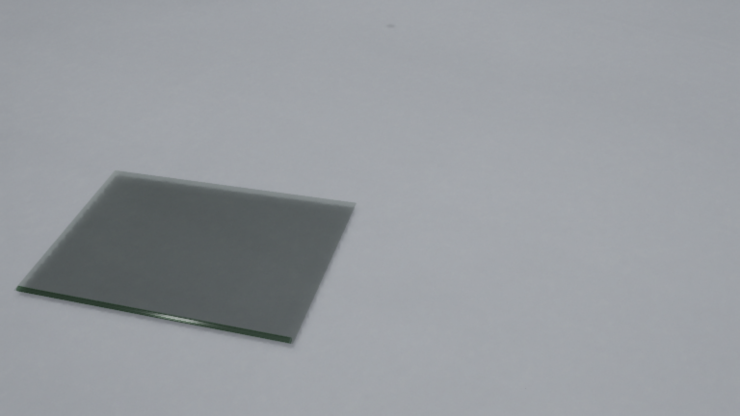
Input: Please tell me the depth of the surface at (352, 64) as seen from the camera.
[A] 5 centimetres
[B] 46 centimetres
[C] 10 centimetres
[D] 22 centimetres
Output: D
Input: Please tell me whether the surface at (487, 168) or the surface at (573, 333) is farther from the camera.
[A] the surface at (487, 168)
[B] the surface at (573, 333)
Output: A
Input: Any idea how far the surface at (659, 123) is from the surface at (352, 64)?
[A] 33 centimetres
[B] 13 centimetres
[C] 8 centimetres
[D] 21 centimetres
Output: C
